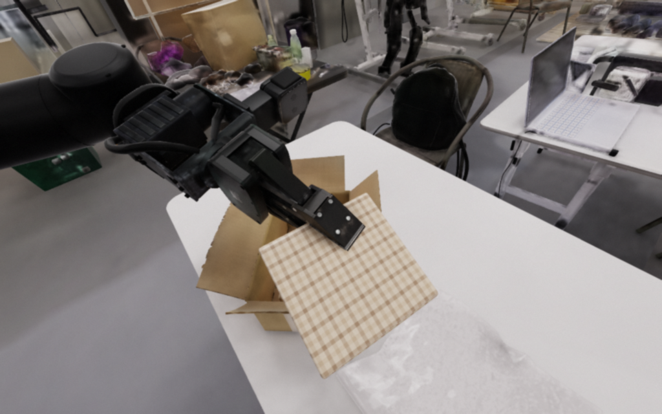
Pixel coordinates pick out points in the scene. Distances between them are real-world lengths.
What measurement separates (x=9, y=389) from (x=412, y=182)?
1.905 meters

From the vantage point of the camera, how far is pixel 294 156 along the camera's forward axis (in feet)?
2.581

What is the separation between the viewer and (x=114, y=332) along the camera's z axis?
131.3 cm

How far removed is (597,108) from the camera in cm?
96.3

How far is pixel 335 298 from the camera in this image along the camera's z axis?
7.72 inches

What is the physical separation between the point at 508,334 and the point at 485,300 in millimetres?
56

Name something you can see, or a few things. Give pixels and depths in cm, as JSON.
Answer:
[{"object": "backpack", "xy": [425, 115], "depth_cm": 127.7}, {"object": "laptop", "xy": [549, 120], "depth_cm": 94.5}, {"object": "beige plaid box", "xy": [383, 291], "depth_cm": 20.0}]

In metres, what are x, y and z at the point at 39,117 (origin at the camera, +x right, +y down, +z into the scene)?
(-0.284, -0.087, 0.262)

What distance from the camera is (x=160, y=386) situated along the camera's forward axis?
112.4cm

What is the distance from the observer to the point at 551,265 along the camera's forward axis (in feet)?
1.552

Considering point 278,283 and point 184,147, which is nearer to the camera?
point 278,283

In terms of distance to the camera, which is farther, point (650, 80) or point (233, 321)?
point (650, 80)

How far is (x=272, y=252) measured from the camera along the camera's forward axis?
209 mm

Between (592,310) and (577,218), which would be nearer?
(592,310)

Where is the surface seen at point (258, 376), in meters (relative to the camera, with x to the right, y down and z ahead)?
(-0.105, 0.246, 0.391)

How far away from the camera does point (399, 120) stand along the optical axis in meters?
1.377

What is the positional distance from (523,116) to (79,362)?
2.159 m

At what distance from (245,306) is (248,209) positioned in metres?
0.143
